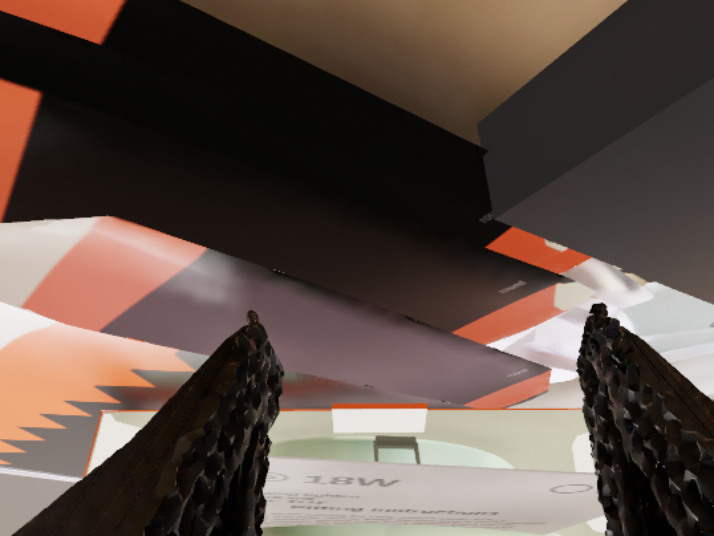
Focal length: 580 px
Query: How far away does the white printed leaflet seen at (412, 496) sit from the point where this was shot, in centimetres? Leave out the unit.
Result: 13.9
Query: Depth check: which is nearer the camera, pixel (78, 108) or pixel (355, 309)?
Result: pixel (78, 108)
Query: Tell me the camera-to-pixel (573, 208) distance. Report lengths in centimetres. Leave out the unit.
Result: 18.1
